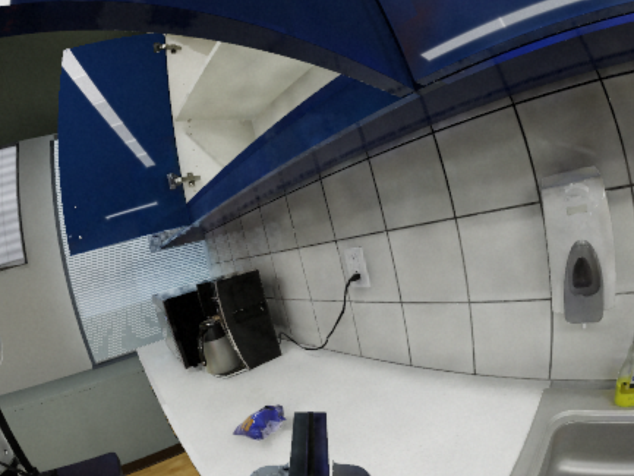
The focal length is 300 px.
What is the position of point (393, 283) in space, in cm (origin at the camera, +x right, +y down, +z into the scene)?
(21.0, 12.4, 79.0)

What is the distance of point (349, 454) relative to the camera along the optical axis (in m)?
0.480

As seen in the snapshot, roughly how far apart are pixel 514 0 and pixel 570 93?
0.372 m

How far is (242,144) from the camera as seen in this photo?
3.585ft

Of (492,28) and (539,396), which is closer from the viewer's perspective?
(492,28)

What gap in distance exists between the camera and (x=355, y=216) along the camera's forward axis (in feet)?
2.785

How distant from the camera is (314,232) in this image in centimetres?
99.9

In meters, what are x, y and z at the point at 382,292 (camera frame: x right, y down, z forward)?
(0.189, 0.154, 0.823)

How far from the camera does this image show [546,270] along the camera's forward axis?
0.476 m

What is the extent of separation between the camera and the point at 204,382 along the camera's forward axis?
3.155 feet

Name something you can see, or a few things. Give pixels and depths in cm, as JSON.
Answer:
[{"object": "cabinet door", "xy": [120, 76], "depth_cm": 81.3}, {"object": "socket", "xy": [359, 262], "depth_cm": 86.1}, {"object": "black coffee maker", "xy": [215, 295], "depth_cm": 99.2}, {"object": "blue snack bag", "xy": [261, 426], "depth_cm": 57.0}, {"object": "steel coffee carafe", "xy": [214, 344], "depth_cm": 101.1}, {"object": "wall dispenser", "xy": [589, 289], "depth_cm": 33.5}]

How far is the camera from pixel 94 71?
761 mm

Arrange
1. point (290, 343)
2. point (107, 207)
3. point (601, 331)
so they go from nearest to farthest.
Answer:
1. point (601, 331)
2. point (107, 207)
3. point (290, 343)

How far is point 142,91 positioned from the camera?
855 mm

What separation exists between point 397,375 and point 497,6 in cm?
83.4

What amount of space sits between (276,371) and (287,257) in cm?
43.6

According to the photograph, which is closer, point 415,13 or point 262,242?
point 415,13

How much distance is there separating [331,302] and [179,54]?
44.74 inches
